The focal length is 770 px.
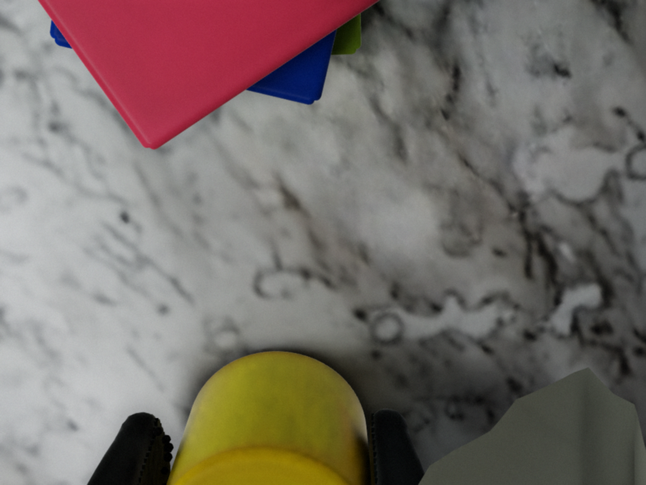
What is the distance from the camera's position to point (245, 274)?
0.406ft

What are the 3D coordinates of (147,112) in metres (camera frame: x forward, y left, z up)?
(0.070, 0.016, 0.012)

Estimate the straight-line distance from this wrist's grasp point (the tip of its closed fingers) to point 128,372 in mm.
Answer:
28

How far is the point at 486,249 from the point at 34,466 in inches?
3.37

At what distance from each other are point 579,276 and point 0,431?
100 mm

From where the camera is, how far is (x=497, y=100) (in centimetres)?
11.5

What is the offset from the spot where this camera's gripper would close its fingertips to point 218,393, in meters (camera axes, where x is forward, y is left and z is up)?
(-0.002, 0.008, 0.006)

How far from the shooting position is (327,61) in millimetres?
84

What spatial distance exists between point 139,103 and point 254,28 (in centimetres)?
1.2

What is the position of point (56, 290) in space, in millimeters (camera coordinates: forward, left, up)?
(125, 43, -8)

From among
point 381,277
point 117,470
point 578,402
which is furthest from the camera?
point 381,277

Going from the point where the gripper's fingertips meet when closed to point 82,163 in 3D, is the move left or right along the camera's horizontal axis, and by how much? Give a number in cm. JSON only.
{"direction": "left", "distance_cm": 2.9}

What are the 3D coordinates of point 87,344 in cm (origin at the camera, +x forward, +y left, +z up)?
(12.7, 3.9, -1.7)

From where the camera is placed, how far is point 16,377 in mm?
129

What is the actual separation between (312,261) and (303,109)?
24 mm

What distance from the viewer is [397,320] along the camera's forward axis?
12.6 centimetres

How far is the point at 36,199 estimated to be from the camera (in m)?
0.120

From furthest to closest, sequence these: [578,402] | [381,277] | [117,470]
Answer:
[381,277]
[117,470]
[578,402]

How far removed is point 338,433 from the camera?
109 millimetres

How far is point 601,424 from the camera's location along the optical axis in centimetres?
1.7

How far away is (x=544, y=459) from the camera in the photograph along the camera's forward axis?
0.057ft

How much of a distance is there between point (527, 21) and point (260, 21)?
58mm

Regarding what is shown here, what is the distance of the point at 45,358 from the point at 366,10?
7.6 cm

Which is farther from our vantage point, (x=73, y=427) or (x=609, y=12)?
(x=73, y=427)

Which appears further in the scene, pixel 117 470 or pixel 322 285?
pixel 322 285
